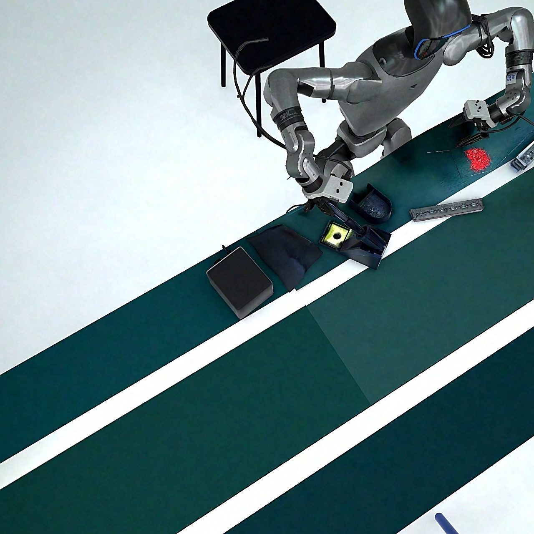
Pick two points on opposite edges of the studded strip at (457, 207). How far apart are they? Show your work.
Actual span ≈ 20.5 cm
Edges: (411, 215), (483, 204)
Apparent span = √((483 - 411)² + (215 - 204)²) = 73 px
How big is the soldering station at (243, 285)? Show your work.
Actual span ≈ 15.3 cm
Edges: (222, 259), (259, 304)
Apparent span = √((259 - 222)² + (304 - 259)²) = 58 px
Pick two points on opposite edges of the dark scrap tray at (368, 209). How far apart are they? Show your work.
Actual span ≈ 8.5 cm
Edges: (362, 217), (382, 193)
Apparent span = √((382 - 362)² + (217 - 193)²) = 31 px
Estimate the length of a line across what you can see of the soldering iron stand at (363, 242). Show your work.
Actual span ≈ 17.6 cm
Edges: (326, 226), (384, 252)
Apparent span = √((384 - 326)² + (252 - 226)²) = 64 px
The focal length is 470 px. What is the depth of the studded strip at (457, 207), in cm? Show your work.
Distance from the camera = focal length × actual span / apparent span = 470 × 20.5 / 73 = 132.0 cm
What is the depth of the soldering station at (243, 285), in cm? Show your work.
Distance from the camera = focal length × actual span / apparent span = 470 × 15.3 / 58 = 124.0 cm
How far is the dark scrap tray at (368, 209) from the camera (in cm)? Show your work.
Distance from the camera = focal length × actual span / apparent span = 470 × 8.5 / 31 = 128.9 cm
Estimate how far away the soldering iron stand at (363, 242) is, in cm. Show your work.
Distance from the camera = focal length × actual span / apparent span = 470 × 17.6 / 64 = 129.2 cm
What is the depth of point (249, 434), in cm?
115.3
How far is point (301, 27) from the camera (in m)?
1.971
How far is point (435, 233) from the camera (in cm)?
131.3
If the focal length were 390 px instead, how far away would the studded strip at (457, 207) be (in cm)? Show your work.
Distance from the camera = focal length × actual span / apparent span = 390 × 20.5 / 73 = 109.5 cm
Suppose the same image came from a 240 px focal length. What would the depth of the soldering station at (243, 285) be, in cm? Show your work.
Distance from the camera = focal length × actual span / apparent span = 240 × 15.3 / 58 = 63.3 cm
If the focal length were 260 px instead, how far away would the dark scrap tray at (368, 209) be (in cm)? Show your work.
Distance from the camera = focal length × actual span / apparent span = 260 × 8.5 / 31 = 71.3 cm
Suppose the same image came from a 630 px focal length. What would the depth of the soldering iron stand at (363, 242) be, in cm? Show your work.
Distance from the camera = focal length × actual span / apparent span = 630 × 17.6 / 64 = 173.2 cm
